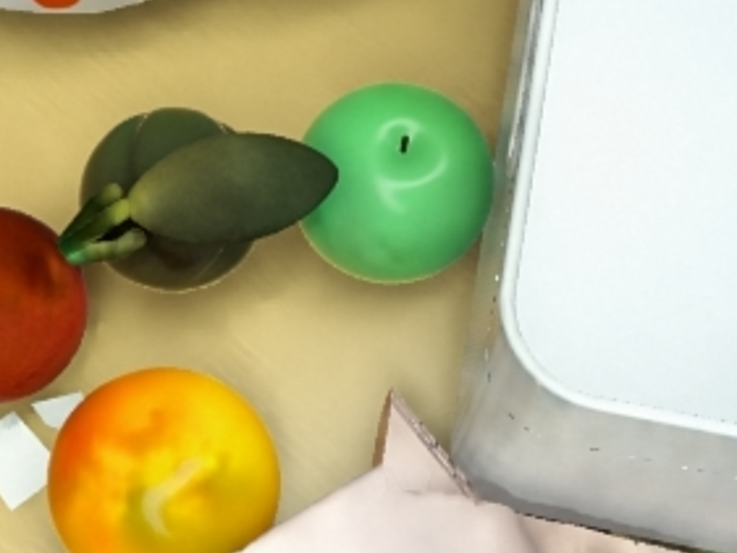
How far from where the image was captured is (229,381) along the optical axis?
0.653 m

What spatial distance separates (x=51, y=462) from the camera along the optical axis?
23.31 inches

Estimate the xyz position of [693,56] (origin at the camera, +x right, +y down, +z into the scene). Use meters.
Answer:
(0.130, -0.089, 0.720)

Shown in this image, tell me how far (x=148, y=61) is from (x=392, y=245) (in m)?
0.146

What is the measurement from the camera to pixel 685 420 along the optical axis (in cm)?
49.9

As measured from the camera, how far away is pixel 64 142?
0.677 m

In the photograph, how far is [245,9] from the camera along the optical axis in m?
0.707

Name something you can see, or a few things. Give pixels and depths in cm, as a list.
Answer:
- yellow-orange fruit [200, 501]: 57.5 cm
- green fruit [436, 166]: 61.6 cm

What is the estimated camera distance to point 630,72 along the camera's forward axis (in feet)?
2.344

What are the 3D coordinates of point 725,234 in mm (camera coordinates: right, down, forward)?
(139, -16, 695)

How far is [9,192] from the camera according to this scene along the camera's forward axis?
66.7 cm

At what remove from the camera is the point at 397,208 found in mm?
612
